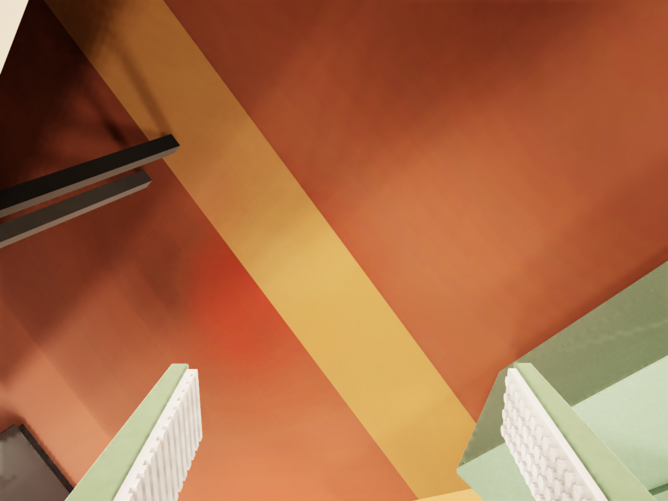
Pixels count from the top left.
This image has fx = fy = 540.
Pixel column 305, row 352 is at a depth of 1.4m.
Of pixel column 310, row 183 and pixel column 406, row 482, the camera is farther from pixel column 406, row 482.
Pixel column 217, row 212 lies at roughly 1.3m from the camera.
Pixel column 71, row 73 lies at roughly 1.4m from the camera.
